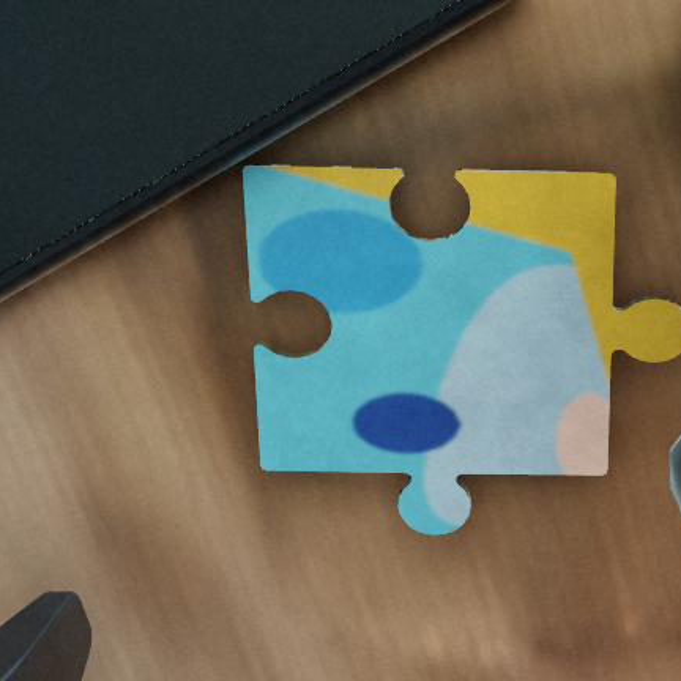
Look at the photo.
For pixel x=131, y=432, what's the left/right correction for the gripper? That's 1.9 inches to the left.
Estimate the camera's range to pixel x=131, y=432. Depth: 6.4 inches.
